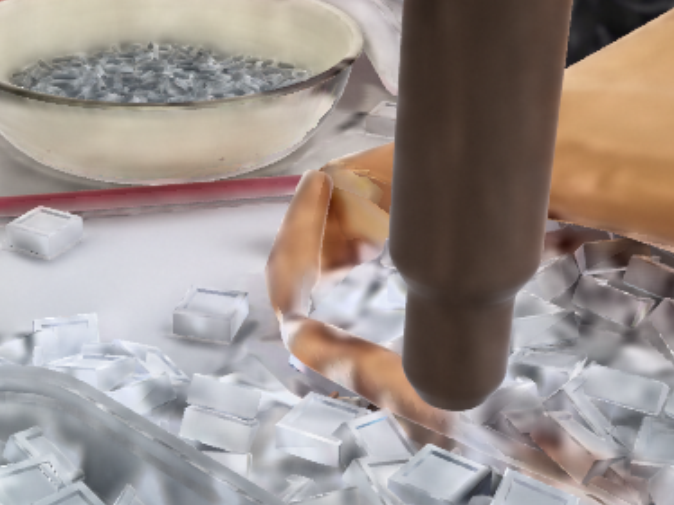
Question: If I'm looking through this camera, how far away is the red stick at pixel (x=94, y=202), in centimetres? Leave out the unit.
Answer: 53

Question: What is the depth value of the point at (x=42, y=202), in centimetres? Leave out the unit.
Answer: 52

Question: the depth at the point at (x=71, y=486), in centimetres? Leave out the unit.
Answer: 33

